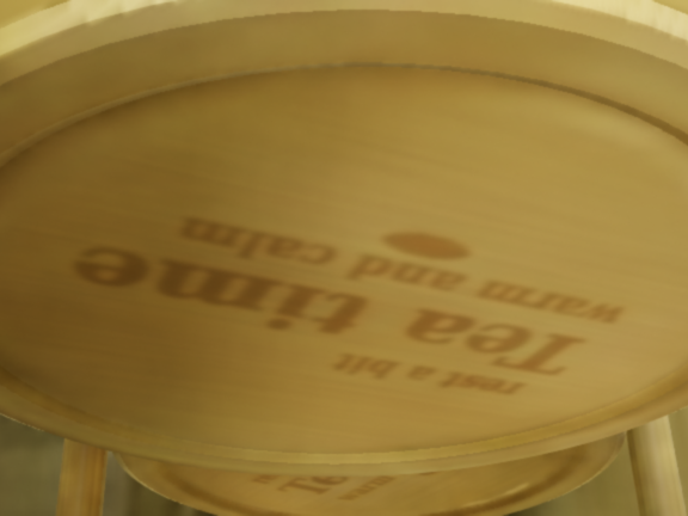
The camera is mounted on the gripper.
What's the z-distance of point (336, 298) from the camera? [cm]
8.5 cm
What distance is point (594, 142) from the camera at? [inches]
2.7 in
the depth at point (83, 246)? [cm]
7.7 cm
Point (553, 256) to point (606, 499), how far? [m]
0.154 m
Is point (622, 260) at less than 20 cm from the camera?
Yes
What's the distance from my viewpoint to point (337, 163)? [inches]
2.7 in
